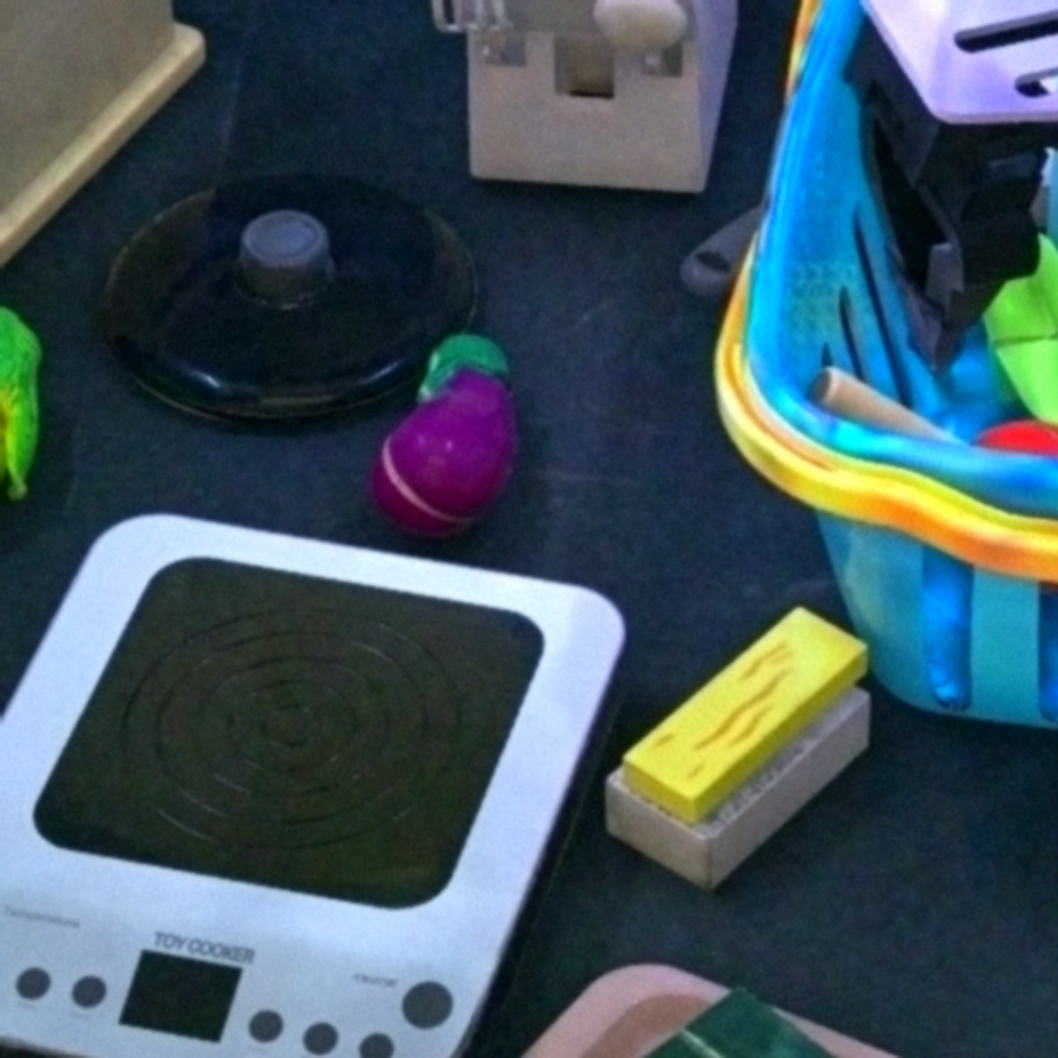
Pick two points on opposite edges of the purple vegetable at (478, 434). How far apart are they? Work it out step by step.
Actual size ≈ 3.1 cm
Edge pixels: (423, 404), (515, 454)
Size in pixels = sqrt((515 - 423)^2 + (454 - 404)^2) = 105 px
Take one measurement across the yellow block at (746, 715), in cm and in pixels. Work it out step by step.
Actual size ≈ 2.7 cm
Edge pixels: (713, 678), (777, 750)
Size in pixels = sqrt((777 - 713)^2 + (750 - 678)^2) = 96 px
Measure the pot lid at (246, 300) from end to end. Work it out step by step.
Actual size ≈ 11.5 cm
Edge pixels: (101, 300), (479, 300)
Size in pixels = 479 - 101 = 378 px
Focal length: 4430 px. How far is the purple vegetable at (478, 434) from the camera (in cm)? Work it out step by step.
Distance = focal length * actual size / size in pixels = 4430 * 3.1 / 105 = 130.8 cm
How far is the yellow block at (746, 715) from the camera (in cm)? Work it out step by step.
Distance = focal length * actual size / size in pixels = 4430 * 2.7 / 96 = 124.6 cm
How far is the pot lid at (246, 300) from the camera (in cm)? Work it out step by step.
Distance = focal length * actual size / size in pixels = 4430 * 11.5 / 378 = 134.8 cm
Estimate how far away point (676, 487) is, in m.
1.312
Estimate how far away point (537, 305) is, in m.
1.371
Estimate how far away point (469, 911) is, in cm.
114.3
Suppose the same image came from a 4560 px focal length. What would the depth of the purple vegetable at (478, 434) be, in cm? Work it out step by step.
Distance = focal length * actual size / size in pixels = 4560 * 3.1 / 105 = 134.6 cm
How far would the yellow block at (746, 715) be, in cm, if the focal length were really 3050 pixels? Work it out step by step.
Distance = focal length * actual size / size in pixels = 3050 * 2.7 / 96 = 85.8 cm
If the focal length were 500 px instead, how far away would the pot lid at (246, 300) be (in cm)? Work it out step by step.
Distance = focal length * actual size / size in pixels = 500 * 11.5 / 378 = 15.2 cm
